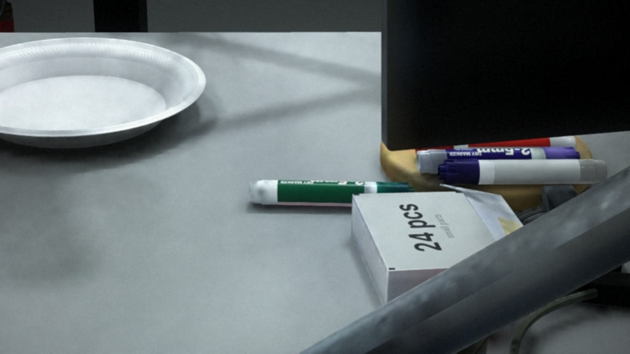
- Which object has the greater depth, the green marker located at (322, 190) or the plate located at (129, 91)? Answer in JSON.
- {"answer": "plate"}
- Compare the depth of the white marker located at (543, 167) and the spot at pixel (466, 6); which is closer to the camera? Answer in JSON.
- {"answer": "spot at pixel (466, 6)"}
- Camera distance of the spot at pixel (542, 66) (meters)? Answer in JSON.
- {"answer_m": 0.654}
- How far off is the spot at pixel (453, 1) from whoever took this picture (meters)? Answer in JSON.
- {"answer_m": 0.629}
- Is the spot at pixel (450, 189) more remote from the camera than the spot at pixel (592, 7)? Answer in JSON.
- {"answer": true}
- Roughly how far is the plate located at (129, 91) from the white marker located at (543, 167) in the actual scene (meters)? Answer in JSON.
- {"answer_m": 0.396}
